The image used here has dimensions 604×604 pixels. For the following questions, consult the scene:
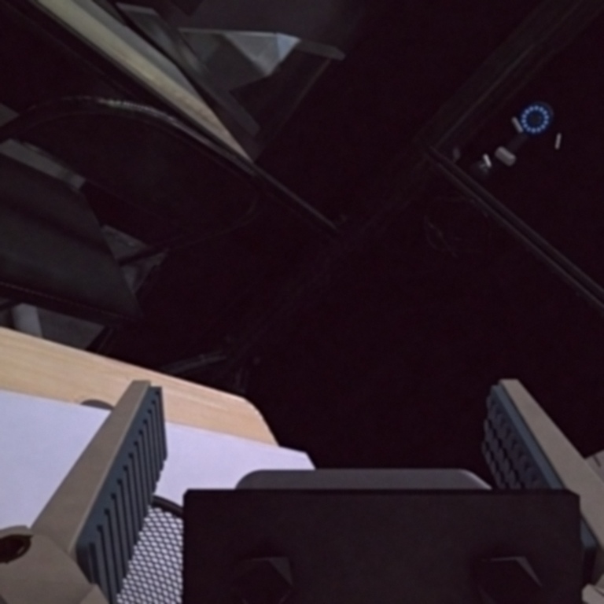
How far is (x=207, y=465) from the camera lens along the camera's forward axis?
0.54m

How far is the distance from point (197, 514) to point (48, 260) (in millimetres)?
1157

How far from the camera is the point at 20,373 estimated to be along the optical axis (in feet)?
1.63

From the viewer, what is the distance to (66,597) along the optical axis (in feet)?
0.28

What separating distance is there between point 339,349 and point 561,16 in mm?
923

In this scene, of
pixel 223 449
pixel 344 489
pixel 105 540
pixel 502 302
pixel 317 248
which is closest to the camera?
pixel 344 489

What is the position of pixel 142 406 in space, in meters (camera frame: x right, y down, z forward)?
(-0.035, 0.023, 0.144)

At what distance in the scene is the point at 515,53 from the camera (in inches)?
55.57

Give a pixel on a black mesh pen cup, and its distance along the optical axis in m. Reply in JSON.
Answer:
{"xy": [166, 505], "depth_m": 0.297}

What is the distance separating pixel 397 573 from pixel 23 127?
94.7 centimetres

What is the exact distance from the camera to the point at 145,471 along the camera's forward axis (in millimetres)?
138

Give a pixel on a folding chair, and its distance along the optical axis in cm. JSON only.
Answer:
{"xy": [166, 161], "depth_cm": 97.0}

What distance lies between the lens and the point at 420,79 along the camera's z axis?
150.8 cm

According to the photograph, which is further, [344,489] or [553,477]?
[553,477]

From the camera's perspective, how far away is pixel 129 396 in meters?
0.15

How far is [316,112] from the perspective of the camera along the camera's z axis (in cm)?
150.1

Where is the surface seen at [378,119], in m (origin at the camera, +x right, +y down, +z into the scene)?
(0.181, -0.429, 1.540)

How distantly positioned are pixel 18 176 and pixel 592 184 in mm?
1221
